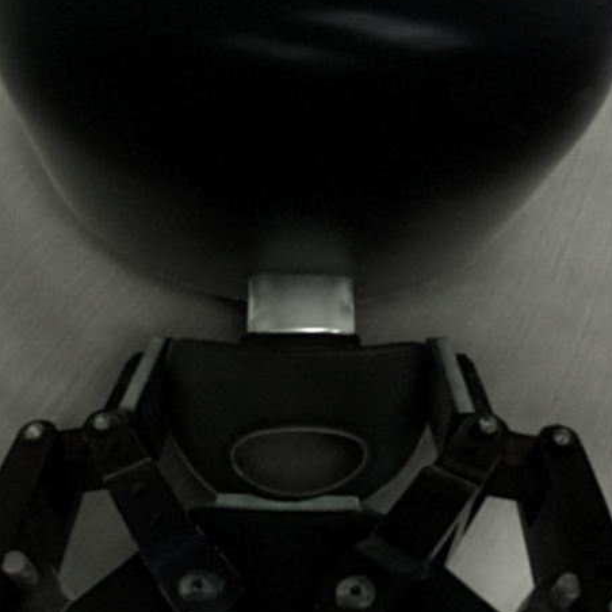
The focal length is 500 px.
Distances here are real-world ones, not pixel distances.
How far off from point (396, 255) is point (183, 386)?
0.071m

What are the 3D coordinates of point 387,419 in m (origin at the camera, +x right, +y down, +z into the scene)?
(0.024, 0.034, 0.144)

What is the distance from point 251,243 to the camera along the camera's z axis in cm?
12.7

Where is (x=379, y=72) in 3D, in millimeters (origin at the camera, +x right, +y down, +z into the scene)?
(13, -43, 83)

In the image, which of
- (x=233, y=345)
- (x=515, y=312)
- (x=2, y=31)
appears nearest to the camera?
(x=2, y=31)

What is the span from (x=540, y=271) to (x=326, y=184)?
12.6 centimetres

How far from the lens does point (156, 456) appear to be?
0.134 m

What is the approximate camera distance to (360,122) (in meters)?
0.089

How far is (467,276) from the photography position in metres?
0.185

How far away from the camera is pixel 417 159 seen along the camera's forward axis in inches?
3.86

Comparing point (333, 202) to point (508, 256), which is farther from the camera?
point (508, 256)

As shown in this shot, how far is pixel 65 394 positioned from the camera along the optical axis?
16.6 cm

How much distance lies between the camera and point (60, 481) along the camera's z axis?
0.377ft

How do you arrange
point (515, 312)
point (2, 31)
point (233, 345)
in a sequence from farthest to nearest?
point (515, 312)
point (233, 345)
point (2, 31)

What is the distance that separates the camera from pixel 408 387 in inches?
5.70

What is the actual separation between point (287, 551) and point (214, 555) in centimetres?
1.7

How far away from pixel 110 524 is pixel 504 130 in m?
0.168

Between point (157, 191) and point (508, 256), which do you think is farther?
point (508, 256)

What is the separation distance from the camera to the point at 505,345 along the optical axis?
0.177 metres

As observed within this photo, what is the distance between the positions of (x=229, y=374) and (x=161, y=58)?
86 mm

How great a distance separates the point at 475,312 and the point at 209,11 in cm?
14.3

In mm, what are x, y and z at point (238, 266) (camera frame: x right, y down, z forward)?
(-19, -11, 141)

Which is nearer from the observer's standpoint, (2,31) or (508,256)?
(2,31)
